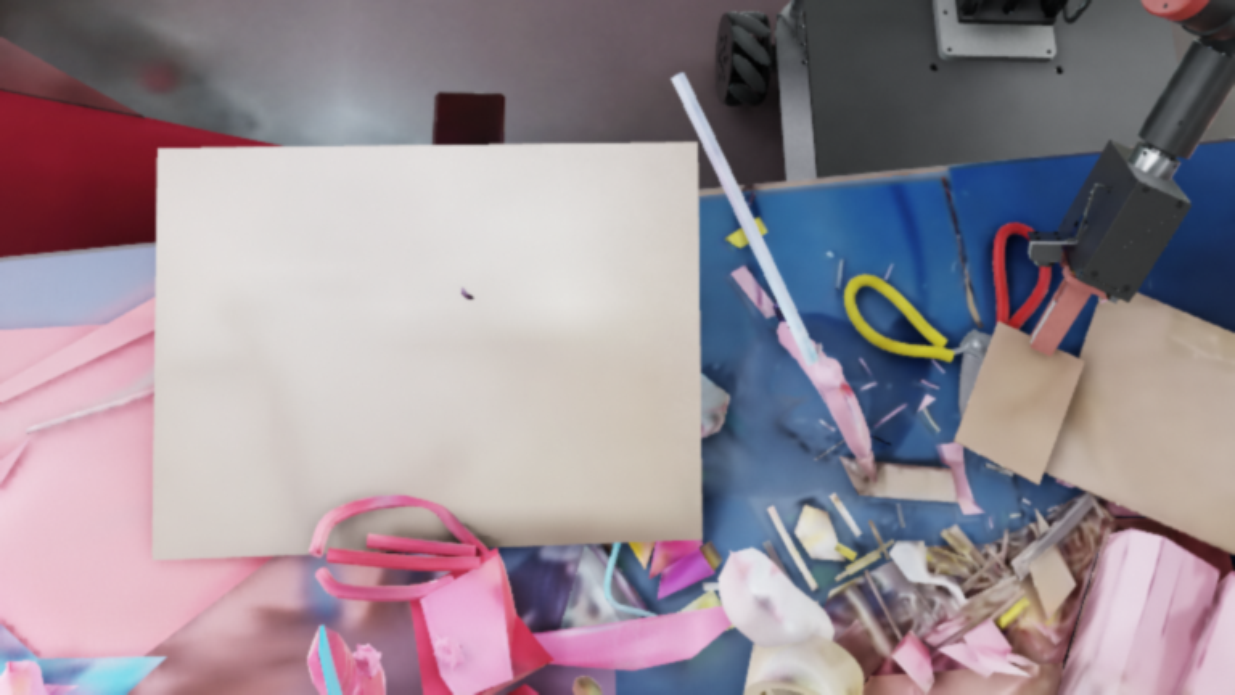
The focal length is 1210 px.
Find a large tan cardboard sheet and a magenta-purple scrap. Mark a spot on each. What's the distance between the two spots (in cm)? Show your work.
Large tan cardboard sheet: at (280, 311), depth ≈ 94.7 cm
Magenta-purple scrap: at (693, 563), depth ≈ 96.9 cm
Difference in the image plane ≈ 38.3 cm
Depth difference = 96.9 − 94.7 = 2.2 cm
Straight-line distance = √(difference in the image plane² + depth difference²) = √(38.3² + 2.2²) = 38.4 cm
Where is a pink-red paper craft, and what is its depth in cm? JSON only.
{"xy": [471, 650], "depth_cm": 87.0}
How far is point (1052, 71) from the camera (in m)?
1.748
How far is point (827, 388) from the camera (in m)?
0.961
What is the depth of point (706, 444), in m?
1.009
